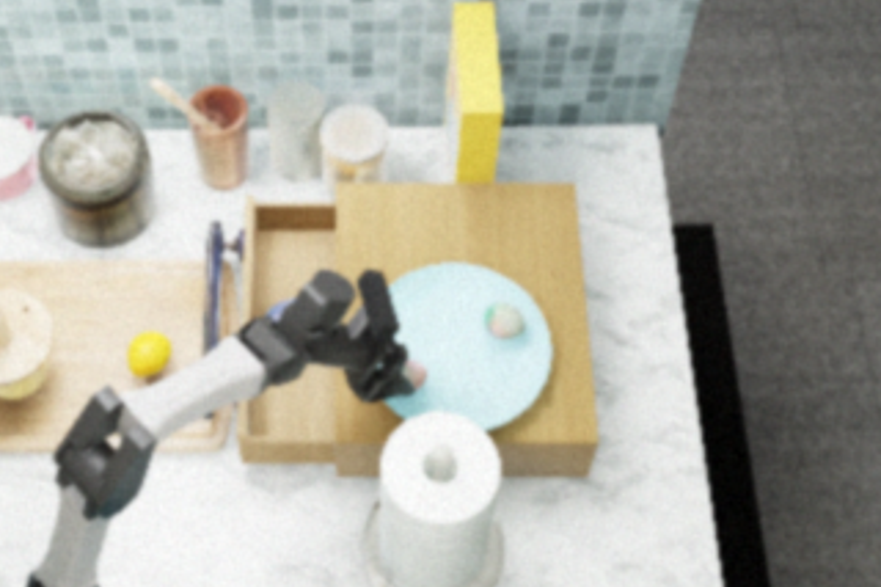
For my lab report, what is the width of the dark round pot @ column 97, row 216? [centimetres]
About 16cm.

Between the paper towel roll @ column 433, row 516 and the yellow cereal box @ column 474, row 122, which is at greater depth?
The yellow cereal box is more distant.

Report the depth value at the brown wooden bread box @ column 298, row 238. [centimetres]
Maybe 243cm.

